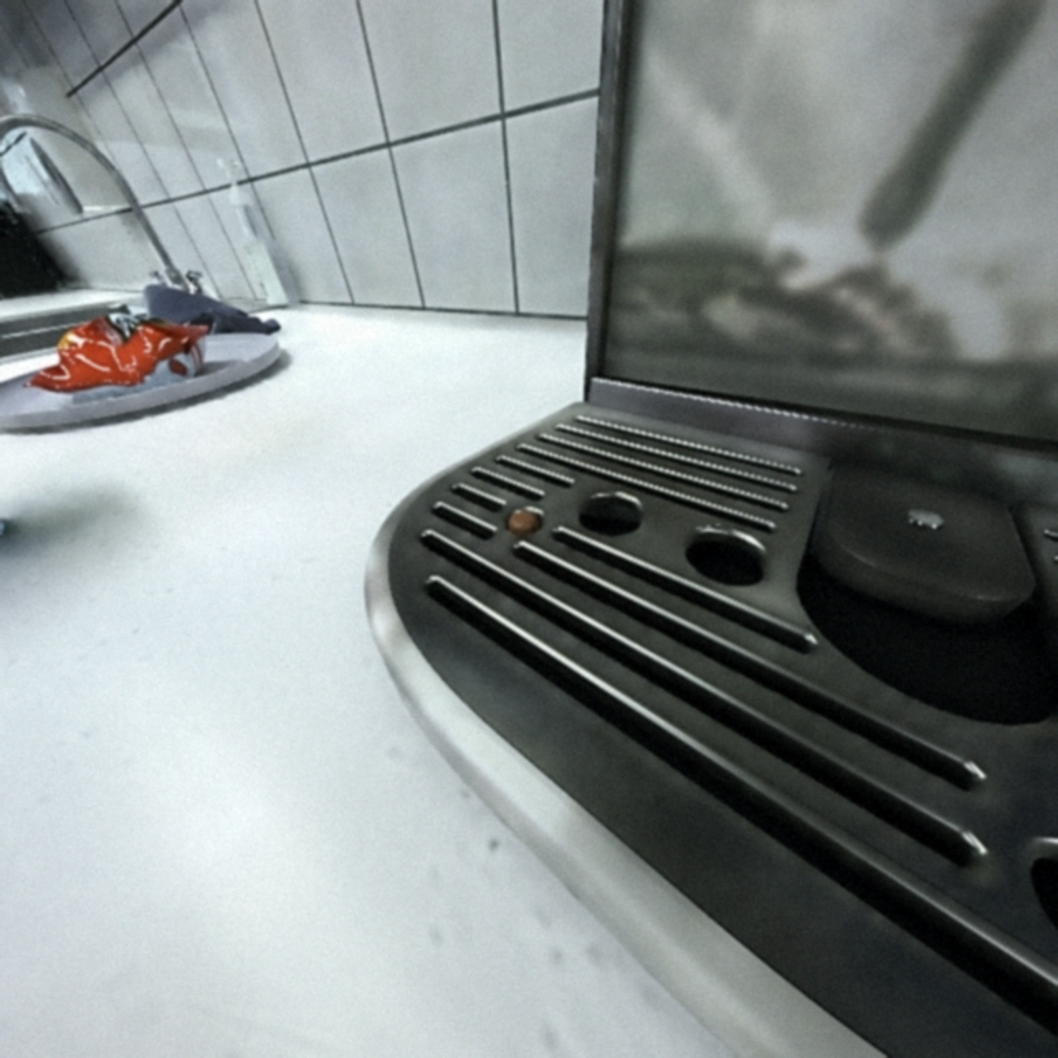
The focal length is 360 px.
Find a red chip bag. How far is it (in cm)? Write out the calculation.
Position in the image: (121, 357)
Edge pixels: (115, 314), (115, 395)
Size in pixels = 395 - 314 = 81 px
Physical size ≈ 7.5 cm
Depth = focal length * physical size / size in pixels = 360 * 7.5 / 81 = 33.3 cm
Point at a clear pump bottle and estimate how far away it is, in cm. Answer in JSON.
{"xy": [281, 288], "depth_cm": 75.4}
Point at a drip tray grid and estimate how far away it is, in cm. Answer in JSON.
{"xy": [891, 977], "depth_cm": 3.9}
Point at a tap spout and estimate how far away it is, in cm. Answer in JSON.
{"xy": [9, 123], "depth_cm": 71.6}
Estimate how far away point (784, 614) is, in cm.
7.5
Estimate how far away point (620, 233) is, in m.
0.141
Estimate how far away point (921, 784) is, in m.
0.052
